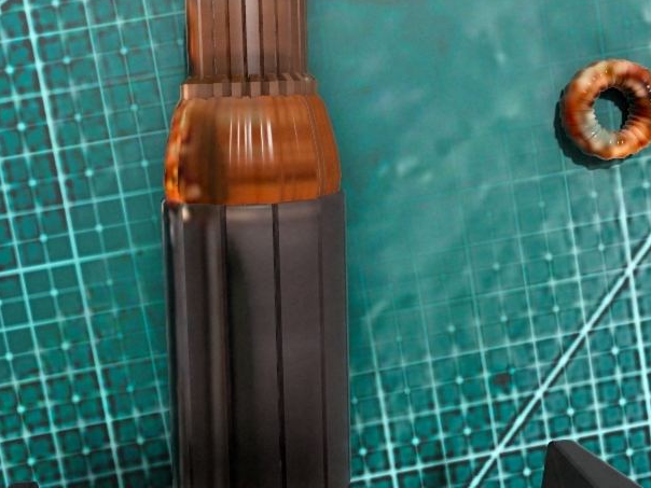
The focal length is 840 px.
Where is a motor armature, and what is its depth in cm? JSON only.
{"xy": [246, 347], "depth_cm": 12.2}
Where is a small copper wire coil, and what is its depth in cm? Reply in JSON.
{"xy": [595, 80], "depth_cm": 14.4}
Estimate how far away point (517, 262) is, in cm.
15.4
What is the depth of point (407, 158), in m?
0.151
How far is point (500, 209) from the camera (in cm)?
15.3
